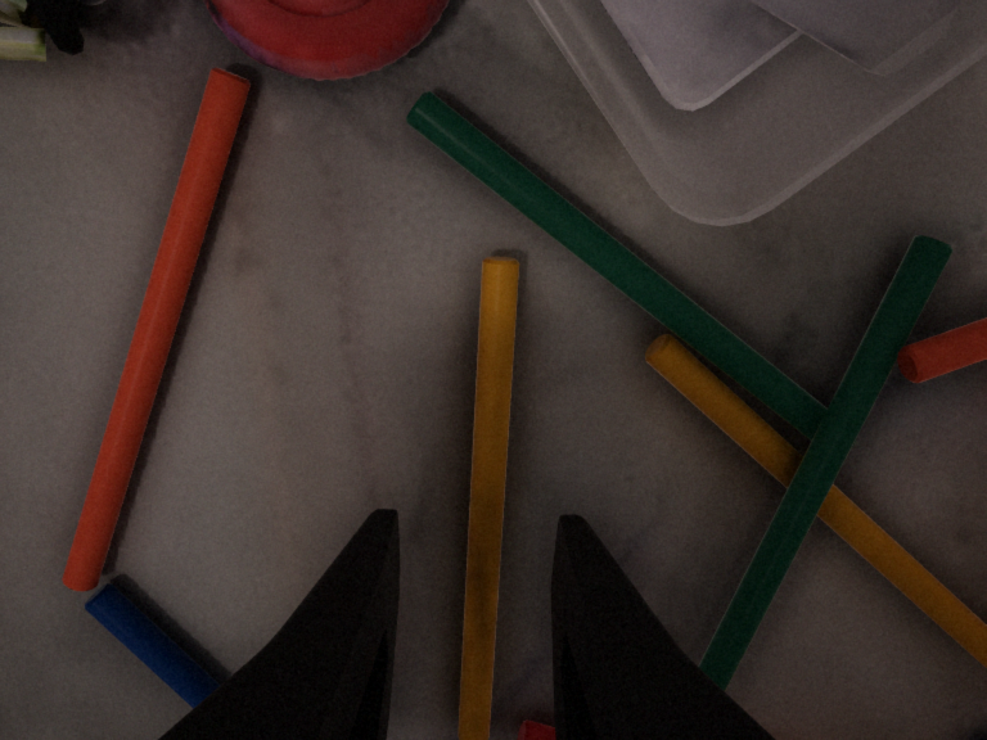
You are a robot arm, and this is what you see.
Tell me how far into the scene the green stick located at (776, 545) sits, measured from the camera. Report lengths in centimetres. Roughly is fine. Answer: 11
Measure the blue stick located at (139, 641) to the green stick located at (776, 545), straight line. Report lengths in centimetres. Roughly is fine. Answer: 9
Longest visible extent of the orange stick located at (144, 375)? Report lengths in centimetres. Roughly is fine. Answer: 7
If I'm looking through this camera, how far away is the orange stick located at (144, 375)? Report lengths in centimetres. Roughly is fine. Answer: 11
